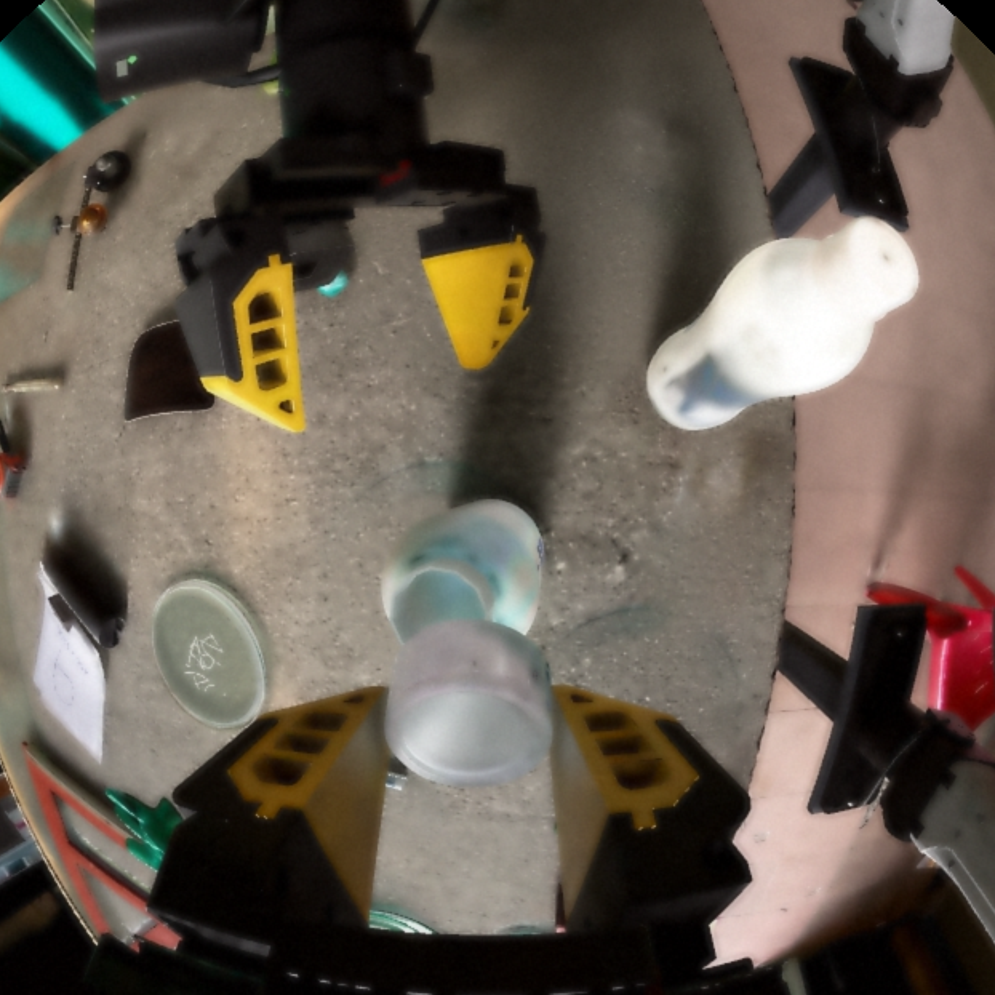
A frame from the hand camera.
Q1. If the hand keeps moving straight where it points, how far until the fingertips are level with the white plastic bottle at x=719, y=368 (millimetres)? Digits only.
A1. 106

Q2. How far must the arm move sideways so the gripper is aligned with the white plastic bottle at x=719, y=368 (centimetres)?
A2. 11 right

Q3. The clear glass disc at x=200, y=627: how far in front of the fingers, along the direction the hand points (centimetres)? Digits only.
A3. 21

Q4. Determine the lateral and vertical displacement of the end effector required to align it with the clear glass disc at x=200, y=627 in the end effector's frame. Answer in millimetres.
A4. 257 left / 136 down

